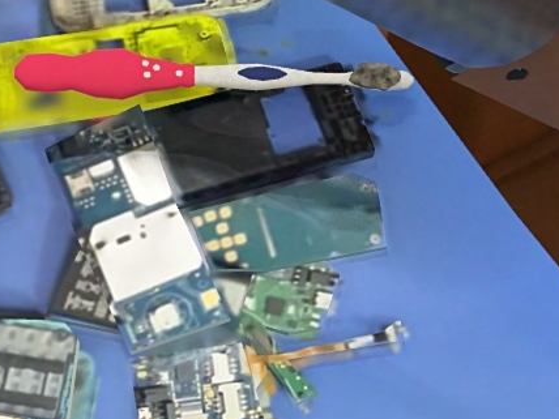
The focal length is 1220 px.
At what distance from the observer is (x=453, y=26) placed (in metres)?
0.253

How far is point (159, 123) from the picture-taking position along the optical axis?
557 mm

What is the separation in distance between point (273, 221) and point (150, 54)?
0.101 metres

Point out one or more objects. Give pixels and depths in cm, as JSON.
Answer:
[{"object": "black phone component", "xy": [69, 303], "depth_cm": 52.2}, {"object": "teal circuit board", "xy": [338, 202], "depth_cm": 54.7}]

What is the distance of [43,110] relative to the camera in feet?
1.836

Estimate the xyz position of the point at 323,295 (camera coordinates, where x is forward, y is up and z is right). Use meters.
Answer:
(0.526, -0.037, 0.019)

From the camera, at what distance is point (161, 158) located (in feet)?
1.803

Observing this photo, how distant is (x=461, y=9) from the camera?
24.7 cm

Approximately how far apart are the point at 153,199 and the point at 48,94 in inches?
2.88

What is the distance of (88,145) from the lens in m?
0.548

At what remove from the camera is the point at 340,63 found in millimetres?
575

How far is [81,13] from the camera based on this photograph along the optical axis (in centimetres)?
58.1

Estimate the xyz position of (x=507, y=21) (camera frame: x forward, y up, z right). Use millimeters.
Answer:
(254, 40, 48)
